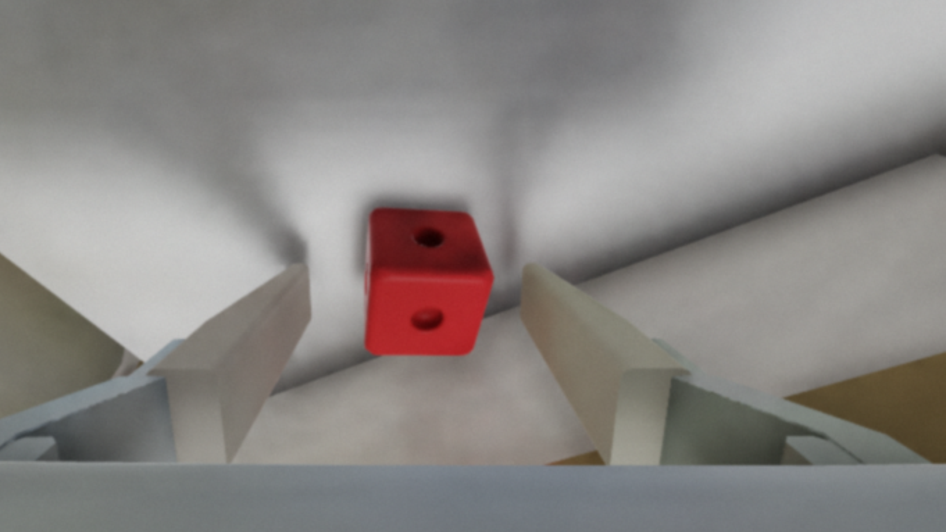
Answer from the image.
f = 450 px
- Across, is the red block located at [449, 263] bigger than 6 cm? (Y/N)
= N.
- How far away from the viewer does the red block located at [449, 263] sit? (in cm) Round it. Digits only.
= 12
